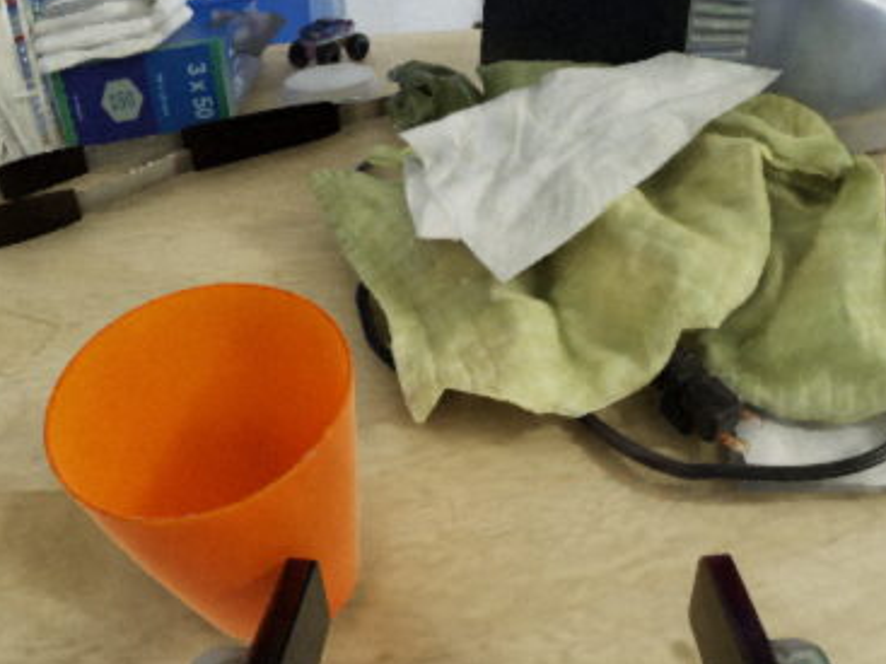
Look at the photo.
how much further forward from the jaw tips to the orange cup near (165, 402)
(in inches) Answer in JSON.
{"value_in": 1.2}

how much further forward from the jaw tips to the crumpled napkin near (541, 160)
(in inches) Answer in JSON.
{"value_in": 5.5}

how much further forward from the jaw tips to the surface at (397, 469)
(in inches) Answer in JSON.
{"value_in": 2.7}

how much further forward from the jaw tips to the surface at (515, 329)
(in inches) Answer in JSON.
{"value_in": 3.5}

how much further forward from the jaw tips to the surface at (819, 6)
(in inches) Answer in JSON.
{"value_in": 9.3}

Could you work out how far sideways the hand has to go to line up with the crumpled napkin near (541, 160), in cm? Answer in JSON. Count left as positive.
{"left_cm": -1.7}

